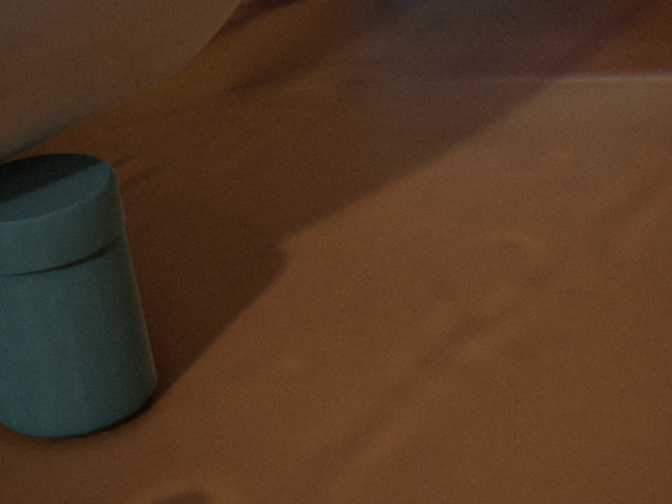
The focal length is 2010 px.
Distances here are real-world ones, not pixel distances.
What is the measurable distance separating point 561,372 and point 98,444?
0.105 meters

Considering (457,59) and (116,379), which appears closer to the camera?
(116,379)

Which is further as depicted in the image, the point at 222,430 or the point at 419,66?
the point at 419,66

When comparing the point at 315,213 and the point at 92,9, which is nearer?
the point at 92,9

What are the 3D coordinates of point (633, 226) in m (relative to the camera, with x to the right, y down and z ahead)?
(0.076, -0.007, 0.512)

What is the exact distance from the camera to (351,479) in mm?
422

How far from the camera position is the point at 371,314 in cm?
49.0

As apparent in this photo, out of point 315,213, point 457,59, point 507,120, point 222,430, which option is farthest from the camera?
point 457,59

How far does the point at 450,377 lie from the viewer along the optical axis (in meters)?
0.455

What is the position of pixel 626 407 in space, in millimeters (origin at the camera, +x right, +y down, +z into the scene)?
(62, 33, 431)

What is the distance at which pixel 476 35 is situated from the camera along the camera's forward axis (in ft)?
2.172

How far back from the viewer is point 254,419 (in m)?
0.451

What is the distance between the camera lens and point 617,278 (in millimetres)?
487

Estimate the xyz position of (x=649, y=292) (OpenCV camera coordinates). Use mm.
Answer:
(74, 10, 478)

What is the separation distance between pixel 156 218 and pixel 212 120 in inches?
2.84

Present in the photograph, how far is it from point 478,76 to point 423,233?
113 mm

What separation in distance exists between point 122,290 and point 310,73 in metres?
0.217

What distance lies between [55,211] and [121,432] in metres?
0.056

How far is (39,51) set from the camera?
0.415 m

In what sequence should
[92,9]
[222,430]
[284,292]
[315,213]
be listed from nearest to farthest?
1. [92,9]
2. [222,430]
3. [284,292]
4. [315,213]

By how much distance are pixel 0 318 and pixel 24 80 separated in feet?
0.187

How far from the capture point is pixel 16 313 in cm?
44.1

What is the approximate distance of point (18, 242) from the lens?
0.432 metres
